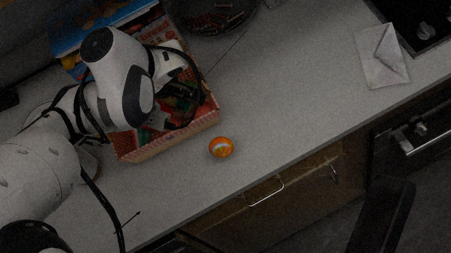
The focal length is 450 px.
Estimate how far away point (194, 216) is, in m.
1.042
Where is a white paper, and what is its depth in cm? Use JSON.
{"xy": [376, 40], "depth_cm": 107.6}
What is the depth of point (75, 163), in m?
0.607
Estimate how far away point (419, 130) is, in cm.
117.9
